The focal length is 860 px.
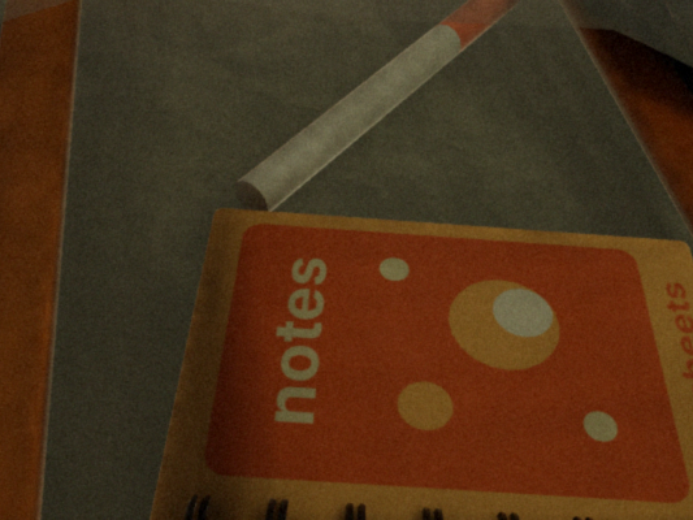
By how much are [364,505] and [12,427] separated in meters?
0.065

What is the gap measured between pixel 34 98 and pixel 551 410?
0.145 metres

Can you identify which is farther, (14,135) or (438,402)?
(14,135)

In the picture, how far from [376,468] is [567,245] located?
69 mm

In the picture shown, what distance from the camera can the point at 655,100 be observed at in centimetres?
23.0

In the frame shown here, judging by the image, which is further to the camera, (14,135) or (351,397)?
(14,135)

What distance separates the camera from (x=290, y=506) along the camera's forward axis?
0.142 meters

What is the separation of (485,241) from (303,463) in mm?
65

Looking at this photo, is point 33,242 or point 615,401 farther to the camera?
point 33,242

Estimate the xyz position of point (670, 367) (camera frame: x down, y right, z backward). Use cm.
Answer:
(2.1, 6.2, -16.5)

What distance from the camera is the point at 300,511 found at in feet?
0.464

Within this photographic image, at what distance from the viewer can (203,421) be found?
0.497ft

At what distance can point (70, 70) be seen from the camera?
0.225 meters

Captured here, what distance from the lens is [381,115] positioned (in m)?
0.217

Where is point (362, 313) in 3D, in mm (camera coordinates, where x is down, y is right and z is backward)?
(11, 3, -169)

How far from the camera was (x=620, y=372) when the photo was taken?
163 mm

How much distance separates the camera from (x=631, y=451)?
0.152 meters
